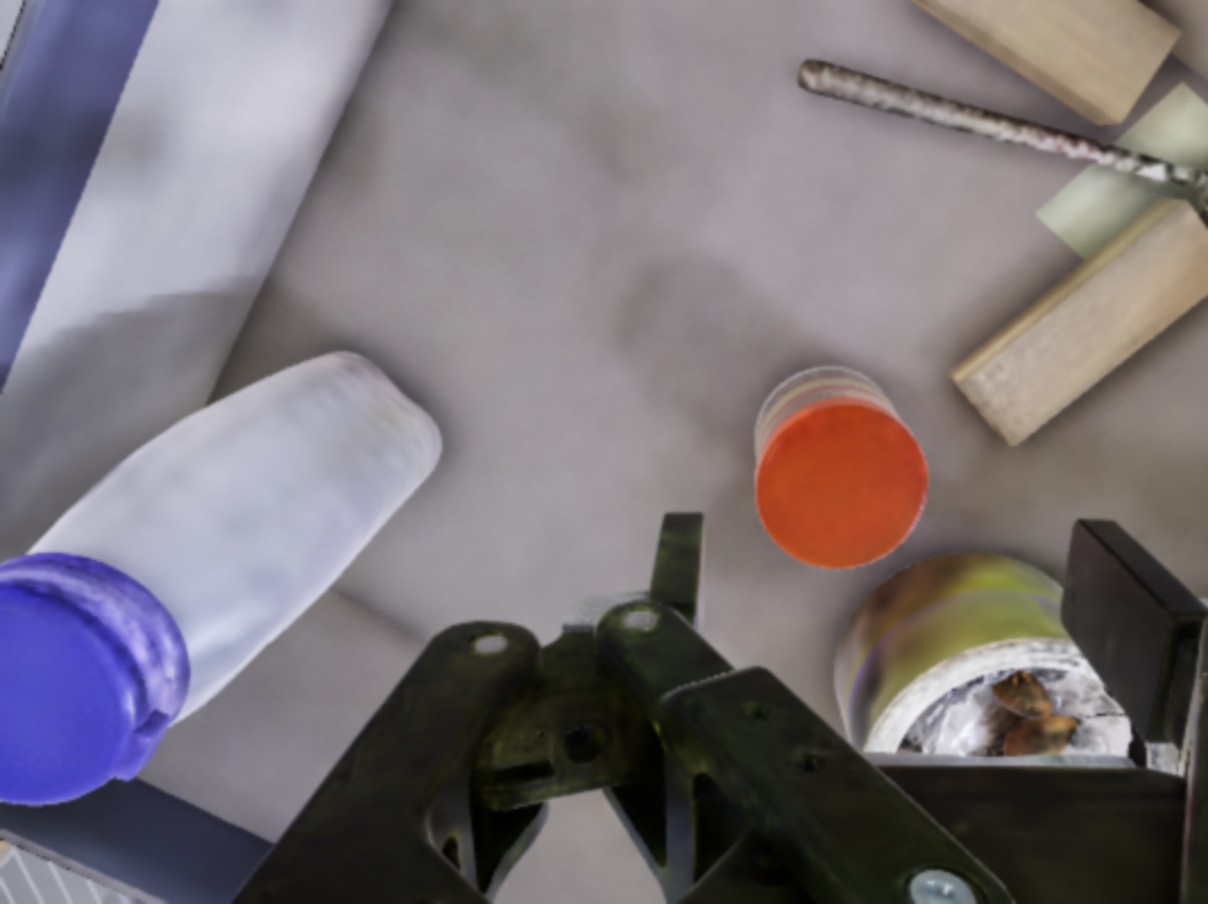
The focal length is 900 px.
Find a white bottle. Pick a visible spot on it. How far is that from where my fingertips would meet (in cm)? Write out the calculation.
Where the fingertips would meet: at (878, 550), depth: about 17.1 cm
White bottle: at (186, 499), depth: about 16.6 cm
Forward = object depth - fingertip depth = 16.6 - 17.1 = -0.5 cm
Right of the fingertips: about -12.8 cm
Down from the fingertips: about -1.0 cm
Total distance = sqrt(forward^2 + right^2 + down^2) = sqrt((-0.5)^2 + (-12.8)^2 + (-1.0)^2) = 12.8 cm
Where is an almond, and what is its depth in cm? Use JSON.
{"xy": [1023, 696], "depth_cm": 25.0}
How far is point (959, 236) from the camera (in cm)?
25.5
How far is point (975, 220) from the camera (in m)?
0.254
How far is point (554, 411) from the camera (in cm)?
26.9
